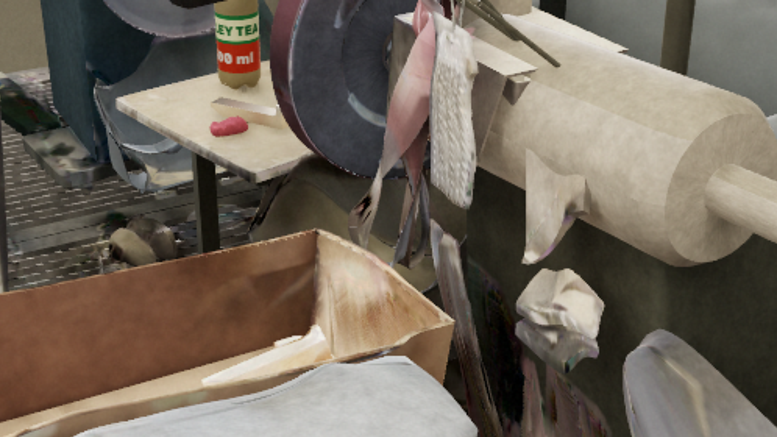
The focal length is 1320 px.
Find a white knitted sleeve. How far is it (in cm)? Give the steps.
Position in the image: (456, 92)
Opposite edges: (450, 199), (455, 25)
Apparent span = sqrt((455 - 450)**2 + (199 - 25)**2) = 174 px
Real span ~ 17.9 cm
Depth = focal length * real span / apparent span = 1320 * 17.9 / 174 = 135.8 cm
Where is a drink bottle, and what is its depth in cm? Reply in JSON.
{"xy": [244, 16], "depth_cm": 195.1}
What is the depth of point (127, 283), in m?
1.247
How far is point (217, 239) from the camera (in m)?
2.150
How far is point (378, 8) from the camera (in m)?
1.558
